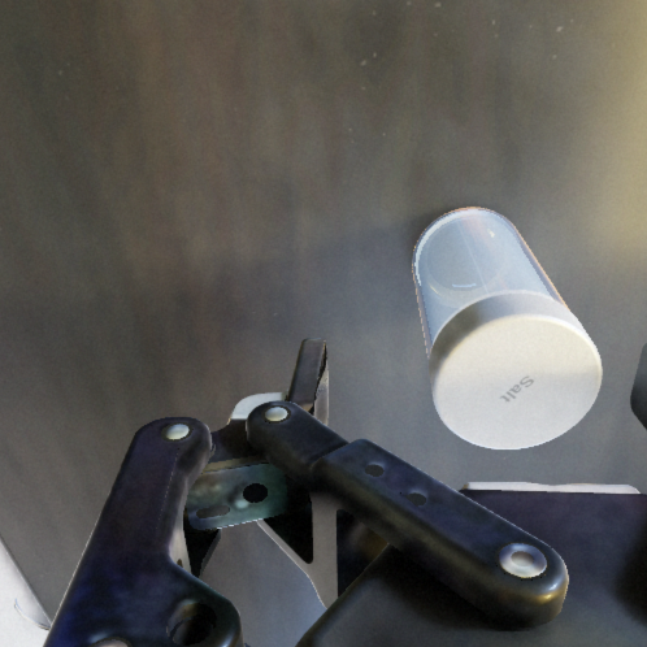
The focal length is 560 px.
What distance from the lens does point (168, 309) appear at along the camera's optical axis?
0.798 feet

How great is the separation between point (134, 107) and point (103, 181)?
31 mm

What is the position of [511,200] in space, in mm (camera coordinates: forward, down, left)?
(210, -46, -71)

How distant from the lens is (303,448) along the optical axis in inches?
3.97

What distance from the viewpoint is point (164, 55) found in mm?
194

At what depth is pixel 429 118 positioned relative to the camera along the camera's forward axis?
197 mm

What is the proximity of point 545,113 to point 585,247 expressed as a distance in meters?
0.06

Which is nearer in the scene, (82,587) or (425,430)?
(82,587)

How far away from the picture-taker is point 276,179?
21.2cm

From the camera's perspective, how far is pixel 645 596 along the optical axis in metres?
0.07

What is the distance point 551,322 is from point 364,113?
106 millimetres

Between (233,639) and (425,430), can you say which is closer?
(233,639)

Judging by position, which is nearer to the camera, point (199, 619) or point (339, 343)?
point (199, 619)

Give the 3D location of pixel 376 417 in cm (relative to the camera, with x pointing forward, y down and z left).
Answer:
(26.6, 4.5, -2.6)

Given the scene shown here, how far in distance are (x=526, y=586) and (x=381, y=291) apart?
17.3 centimetres

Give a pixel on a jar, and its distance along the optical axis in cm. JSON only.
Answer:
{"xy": [476, 256], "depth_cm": 16.9}

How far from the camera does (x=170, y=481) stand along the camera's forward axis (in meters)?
0.09

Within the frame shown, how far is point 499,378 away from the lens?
5.64 inches
